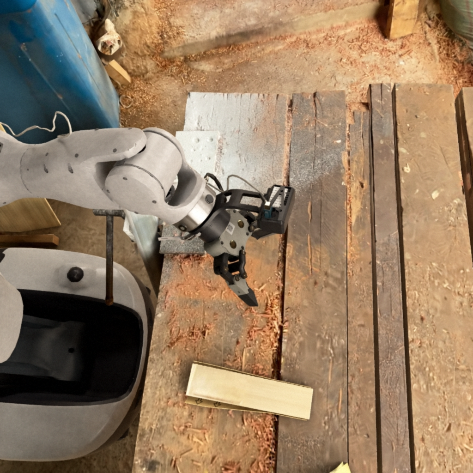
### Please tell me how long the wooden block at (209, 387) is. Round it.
Roughly 0.2 meters.

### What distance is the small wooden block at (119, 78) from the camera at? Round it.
Roughly 1.9 meters.

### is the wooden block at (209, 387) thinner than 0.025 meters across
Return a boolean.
False

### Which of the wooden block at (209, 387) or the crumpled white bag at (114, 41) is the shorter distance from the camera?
The wooden block.

